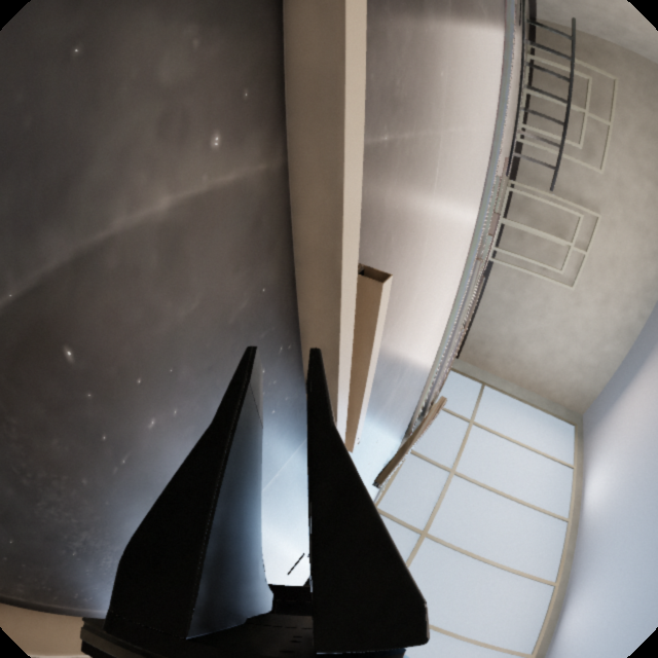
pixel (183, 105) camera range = 9 centimetres
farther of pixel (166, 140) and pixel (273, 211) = pixel (273, 211)
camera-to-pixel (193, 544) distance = 5 centimetres
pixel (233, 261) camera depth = 15 centimetres
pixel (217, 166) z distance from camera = 12 centimetres
